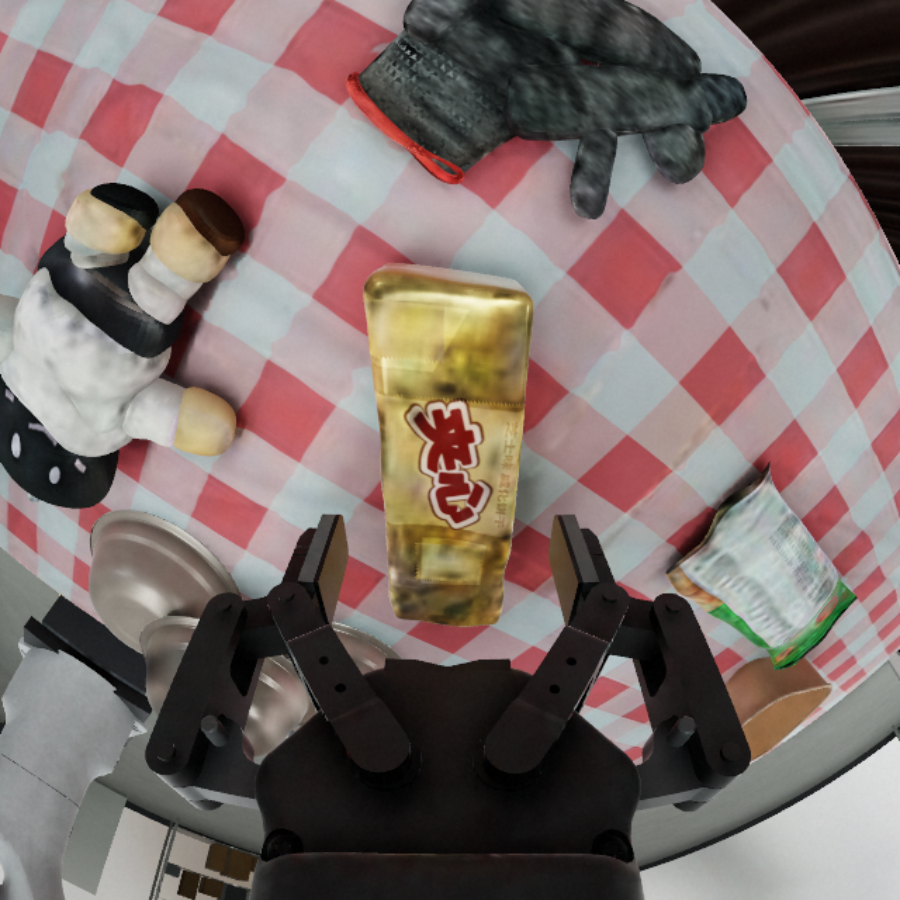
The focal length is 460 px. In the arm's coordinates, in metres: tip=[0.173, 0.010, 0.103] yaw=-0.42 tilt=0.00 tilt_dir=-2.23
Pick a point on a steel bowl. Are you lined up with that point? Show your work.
Steel bowl: at (146, 575)
Spot straight below the gripper: (448, 494)
Offset right in the picture ≈ -0.184 m
Offset up in the picture ≈ -0.072 m
Picture right, in the arm's axes = (cos(yaw), sin(yaw)) = (cos(-0.42), sin(-0.42)) = (0.913, -0.408)
Picture up, in the arm's axes = (-sin(yaw), cos(yaw)) = (0.408, 0.913)
Move = offset right * picture right + offset up * picture up = -0.184 * (0.913, -0.408) + (-0.072) * (0.408, 0.913) = (-0.197, 0.009) m
Goal = tip + move = (0.173, 0.010) + (-0.197, 0.009) = (-0.024, 0.019) m
Distance to move = sqrt((-0.197)^2 + 0.009^2) = 0.197 m
Lined up (within 0.02 m)? 0.197 >= 0.02, so no
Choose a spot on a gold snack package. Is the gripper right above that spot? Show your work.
Gold snack package: at (473, 329)
Spot straight below the gripper: (448, 494)
Offset right in the picture ≈ 0.009 m
Offset up in the picture ≈ 0.069 m
Picture right, in the arm's axes = (cos(yaw), sin(yaw)) = (cos(-0.42), sin(-0.42)) = (0.913, -0.408)
Picture up, in the arm's axes = (-sin(yaw), cos(yaw)) = (0.408, 0.913)
Move = offset right * picture right + offset up * picture up = 0.009 * (0.913, -0.408) + 0.069 * (0.408, 0.913) = (0.036, 0.059) m
Goal = tip + move = (0.173, 0.010) + (0.036, 0.059) = (0.209, 0.069) m
Distance to move = sqrt(0.036^2 + 0.059^2) = 0.069 m
Lined up (within 0.02 m)? 0.069 >= 0.02, so no
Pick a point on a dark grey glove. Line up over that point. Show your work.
Dark grey glove: at (476, 94)
Spot straight below the gripper: (448, 494)
Offset right in the picture ≈ 0.010 m
Offset up in the picture ≈ 0.158 m
Picture right, in the arm's axes = (cos(yaw), sin(yaw)) = (cos(-0.42), sin(-0.42)) = (0.913, -0.408)
Picture up, in the arm's axes = (-sin(yaw), cos(yaw)) = (0.408, 0.913)
Move = offset right * picture right + offset up * picture up = 0.010 * (0.913, -0.408) + 0.158 * (0.408, 0.913) = (0.074, 0.140) m
Goal = tip + move = (0.173, 0.010) + (0.074, 0.140) = (0.247, 0.150) m
Distance to move = sqrt(0.074^2 + 0.140^2) = 0.158 m
Lined up before moving (within 0.02 m)? 0.158 >= 0.02, so no
